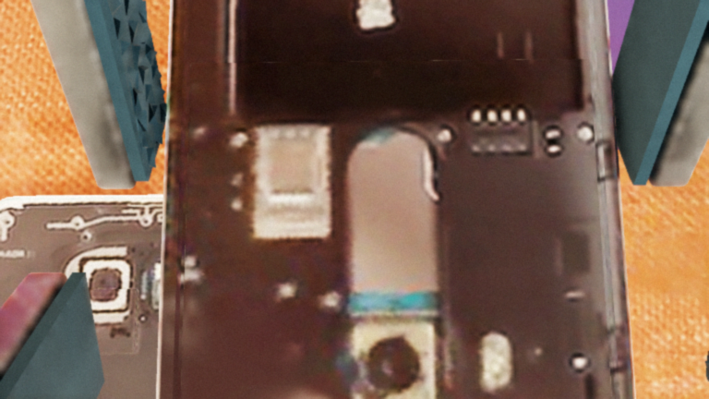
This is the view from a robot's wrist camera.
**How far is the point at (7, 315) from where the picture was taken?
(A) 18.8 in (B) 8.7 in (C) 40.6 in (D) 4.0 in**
(D)

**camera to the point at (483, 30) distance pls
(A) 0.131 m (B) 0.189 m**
(A)

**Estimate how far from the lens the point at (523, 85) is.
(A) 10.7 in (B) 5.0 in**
(B)

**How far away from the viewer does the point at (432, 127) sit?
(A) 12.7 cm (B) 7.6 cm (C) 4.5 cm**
(A)

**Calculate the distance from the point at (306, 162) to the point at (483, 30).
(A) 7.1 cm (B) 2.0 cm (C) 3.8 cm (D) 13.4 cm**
(C)

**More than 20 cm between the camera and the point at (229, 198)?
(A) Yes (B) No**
(B)

